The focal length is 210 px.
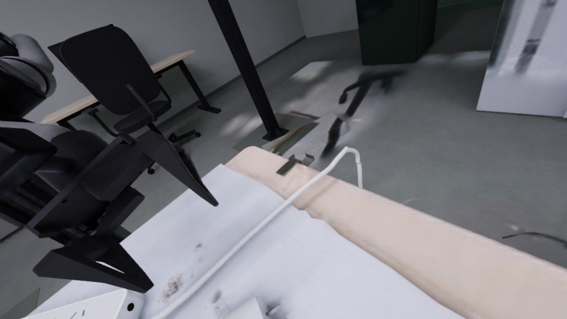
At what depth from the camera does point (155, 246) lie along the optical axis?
324mm

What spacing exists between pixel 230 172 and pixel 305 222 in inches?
7.85

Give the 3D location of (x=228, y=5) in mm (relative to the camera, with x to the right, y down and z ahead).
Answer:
(-320, -902, 1225)

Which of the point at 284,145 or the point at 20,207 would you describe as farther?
the point at 284,145

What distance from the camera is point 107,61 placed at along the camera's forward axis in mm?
1488

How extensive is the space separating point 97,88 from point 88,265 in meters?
1.857

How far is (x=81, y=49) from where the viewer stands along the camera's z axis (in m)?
1.368

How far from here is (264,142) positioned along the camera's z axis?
1.772m

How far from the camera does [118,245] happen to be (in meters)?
0.217

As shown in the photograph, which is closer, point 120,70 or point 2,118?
point 2,118

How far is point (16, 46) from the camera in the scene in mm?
358

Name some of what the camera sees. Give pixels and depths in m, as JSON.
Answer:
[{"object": "white power cord", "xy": [322, 174], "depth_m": 0.312}]

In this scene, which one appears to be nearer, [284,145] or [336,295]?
[336,295]

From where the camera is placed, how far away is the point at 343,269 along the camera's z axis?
212 millimetres

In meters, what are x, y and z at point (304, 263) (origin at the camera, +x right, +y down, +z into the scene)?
(0.023, 0.114, 0.230)

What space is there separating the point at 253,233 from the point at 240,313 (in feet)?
0.314

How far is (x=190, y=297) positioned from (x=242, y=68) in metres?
1.422

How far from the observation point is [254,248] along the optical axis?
264 millimetres
